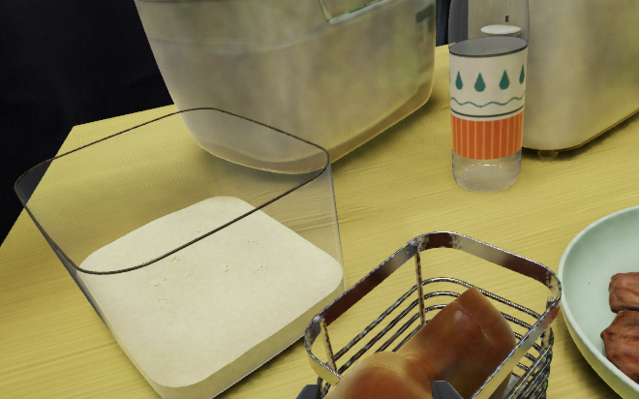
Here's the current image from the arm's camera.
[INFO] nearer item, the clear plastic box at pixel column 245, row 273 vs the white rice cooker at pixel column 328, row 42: clear plastic box
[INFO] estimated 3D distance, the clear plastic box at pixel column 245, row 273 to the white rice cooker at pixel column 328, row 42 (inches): 10.8
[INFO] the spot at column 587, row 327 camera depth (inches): 11.5
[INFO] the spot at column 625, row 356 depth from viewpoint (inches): 10.2
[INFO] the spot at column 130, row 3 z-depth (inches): 41.9
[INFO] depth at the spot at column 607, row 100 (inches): 19.0
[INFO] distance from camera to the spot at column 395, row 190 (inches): 19.5
